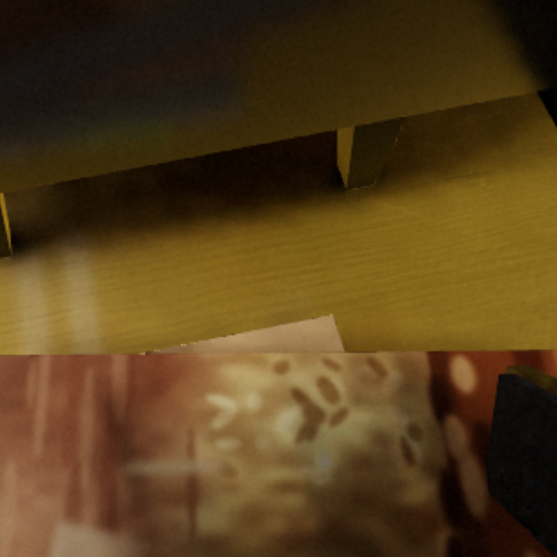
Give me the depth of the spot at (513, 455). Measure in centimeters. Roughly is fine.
I'd estimate 8 centimeters.

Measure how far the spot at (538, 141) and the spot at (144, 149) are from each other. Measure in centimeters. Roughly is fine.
roughly 32 centimeters

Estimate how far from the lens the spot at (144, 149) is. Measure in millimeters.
Maybe 147 millimeters.

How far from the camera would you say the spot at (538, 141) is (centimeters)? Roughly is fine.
The camera is 36 centimeters from the spot at (538, 141).

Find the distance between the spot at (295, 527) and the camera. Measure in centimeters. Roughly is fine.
It's roughly 14 centimeters from the lens.

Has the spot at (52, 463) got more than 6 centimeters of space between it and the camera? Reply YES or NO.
YES

